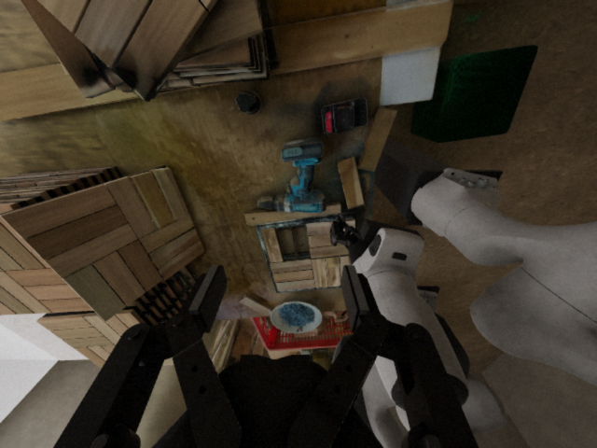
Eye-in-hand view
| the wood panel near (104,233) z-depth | 17.8 inches |
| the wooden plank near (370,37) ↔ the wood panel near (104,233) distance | 27.3 inches |
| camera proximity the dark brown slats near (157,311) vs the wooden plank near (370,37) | The wooden plank |
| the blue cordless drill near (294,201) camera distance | 21.5 inches |
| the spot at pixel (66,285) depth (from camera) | 17.9 inches |
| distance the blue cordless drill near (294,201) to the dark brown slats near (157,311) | 21.8 inches |
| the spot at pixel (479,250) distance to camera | 15.6 inches |
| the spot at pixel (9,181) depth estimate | 19.9 inches |
